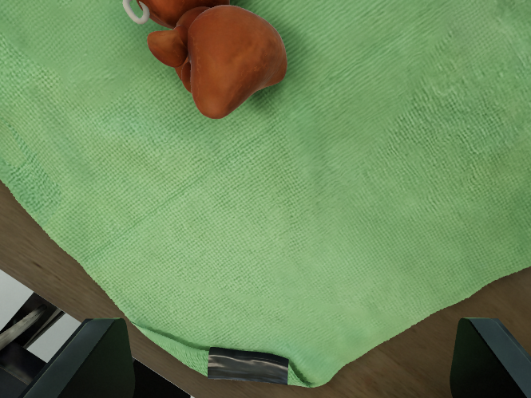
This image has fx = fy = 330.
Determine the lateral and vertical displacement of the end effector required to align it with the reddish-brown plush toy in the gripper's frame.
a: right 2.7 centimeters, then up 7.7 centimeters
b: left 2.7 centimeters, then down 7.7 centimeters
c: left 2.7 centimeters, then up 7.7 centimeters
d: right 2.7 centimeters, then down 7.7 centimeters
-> c
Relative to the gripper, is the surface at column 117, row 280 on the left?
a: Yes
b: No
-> a
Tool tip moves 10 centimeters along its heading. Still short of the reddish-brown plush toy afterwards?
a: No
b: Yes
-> a
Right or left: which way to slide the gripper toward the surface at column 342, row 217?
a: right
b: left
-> a
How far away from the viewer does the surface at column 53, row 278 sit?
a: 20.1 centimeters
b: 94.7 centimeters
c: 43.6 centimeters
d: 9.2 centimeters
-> a
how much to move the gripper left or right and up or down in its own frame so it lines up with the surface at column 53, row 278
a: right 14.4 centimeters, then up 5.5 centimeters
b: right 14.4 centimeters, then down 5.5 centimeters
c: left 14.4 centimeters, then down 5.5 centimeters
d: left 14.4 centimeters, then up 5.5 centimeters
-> c
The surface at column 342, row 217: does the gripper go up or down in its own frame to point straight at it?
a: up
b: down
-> b
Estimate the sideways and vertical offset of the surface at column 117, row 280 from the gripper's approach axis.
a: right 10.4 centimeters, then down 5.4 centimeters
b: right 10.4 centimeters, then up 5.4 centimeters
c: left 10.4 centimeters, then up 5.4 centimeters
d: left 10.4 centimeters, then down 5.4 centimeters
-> d
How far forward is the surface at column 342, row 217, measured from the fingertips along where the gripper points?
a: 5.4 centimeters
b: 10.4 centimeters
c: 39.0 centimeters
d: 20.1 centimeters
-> b
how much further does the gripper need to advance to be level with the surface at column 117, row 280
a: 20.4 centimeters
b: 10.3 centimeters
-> b
